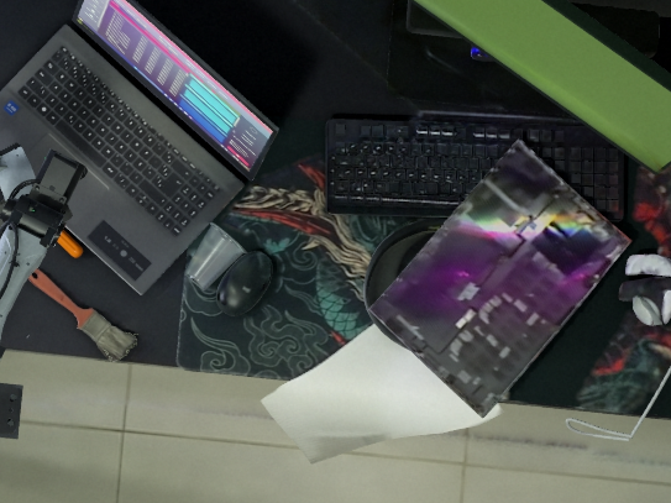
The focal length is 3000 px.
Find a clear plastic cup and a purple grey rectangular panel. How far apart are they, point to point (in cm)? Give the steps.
Clear plastic cup: pixel (211, 258), depth ≈ 443.3 cm
Purple grey rectangular panel: pixel (549, 257), depth ≈ 445.5 cm
Difference in the image plane ≈ 50.3 cm
Depth difference = 445.5 − 443.3 = 2.2 cm
Straight-line distance = √(difference in the image plane² + depth difference²) = √(50.3² + 2.2²) = 50.3 cm
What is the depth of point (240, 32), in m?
4.54
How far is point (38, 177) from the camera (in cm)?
418.8
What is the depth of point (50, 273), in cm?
447.4
